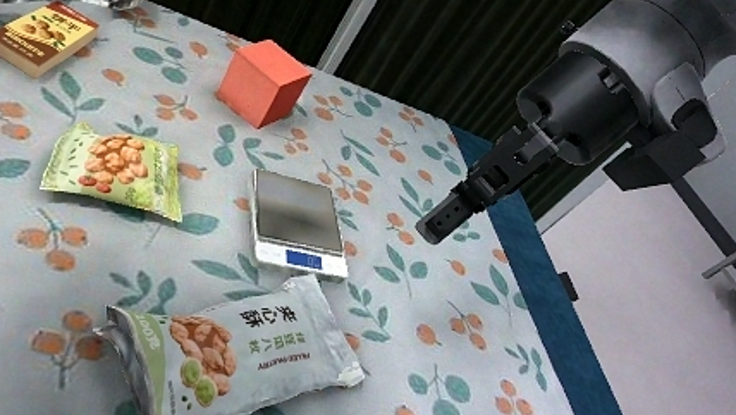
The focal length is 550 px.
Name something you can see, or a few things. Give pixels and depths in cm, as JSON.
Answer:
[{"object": "kitchen scale", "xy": [291, 231], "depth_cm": 55.3}, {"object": "green yellow snack bag", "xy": [153, 181], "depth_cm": 48.7}, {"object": "white snack bag", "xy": [269, 336], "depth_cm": 43.3}, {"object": "orange red cube", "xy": [251, 76], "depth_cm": 63.7}]

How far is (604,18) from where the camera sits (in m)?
0.42

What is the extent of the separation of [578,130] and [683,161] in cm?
6.7

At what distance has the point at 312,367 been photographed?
45.7 centimetres

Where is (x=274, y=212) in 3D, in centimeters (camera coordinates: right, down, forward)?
(-9.8, 0.6, 55.8)

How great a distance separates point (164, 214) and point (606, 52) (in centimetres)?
37.5

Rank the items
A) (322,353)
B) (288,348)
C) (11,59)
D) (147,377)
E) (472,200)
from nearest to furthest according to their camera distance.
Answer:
1. (147,377)
2. (472,200)
3. (288,348)
4. (322,353)
5. (11,59)

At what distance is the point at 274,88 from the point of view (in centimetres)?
63.2

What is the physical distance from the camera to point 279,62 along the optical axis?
2.167 feet

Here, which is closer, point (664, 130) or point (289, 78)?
point (664, 130)

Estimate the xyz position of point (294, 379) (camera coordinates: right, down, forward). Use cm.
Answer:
(-6.0, 14.0, 43.8)

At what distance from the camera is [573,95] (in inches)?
15.89

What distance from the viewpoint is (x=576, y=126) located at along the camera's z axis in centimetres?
40.3

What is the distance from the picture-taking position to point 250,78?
2.096 feet

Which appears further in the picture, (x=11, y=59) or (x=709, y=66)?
(x=11, y=59)

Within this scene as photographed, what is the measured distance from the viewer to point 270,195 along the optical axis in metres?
0.57

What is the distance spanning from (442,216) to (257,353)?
176mm

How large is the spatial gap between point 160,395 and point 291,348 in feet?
0.40
